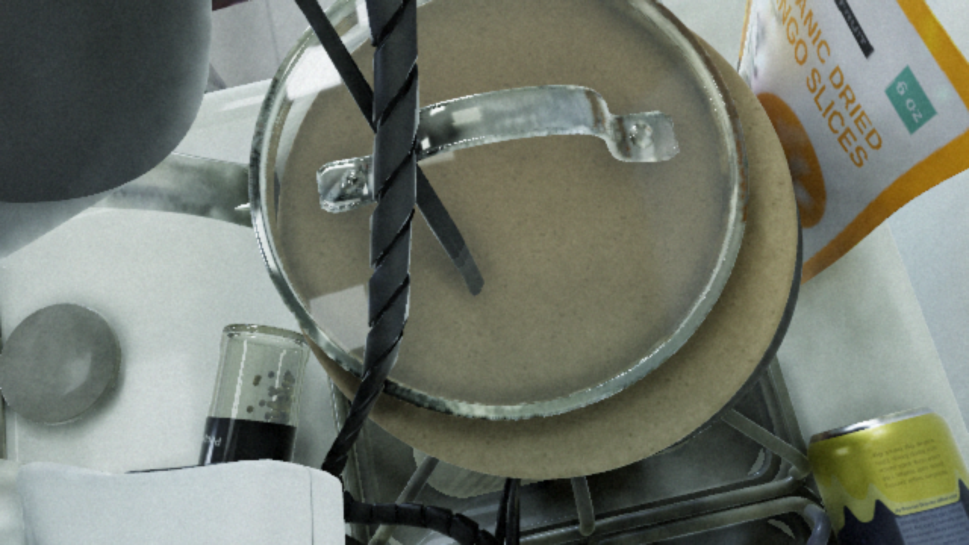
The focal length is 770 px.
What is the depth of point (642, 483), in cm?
38.1
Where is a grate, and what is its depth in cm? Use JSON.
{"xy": [789, 451], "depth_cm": 33.7}
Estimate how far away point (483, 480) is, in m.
0.392
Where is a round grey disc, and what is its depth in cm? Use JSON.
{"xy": [53, 350], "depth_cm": 39.8}
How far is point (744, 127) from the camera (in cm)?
27.6
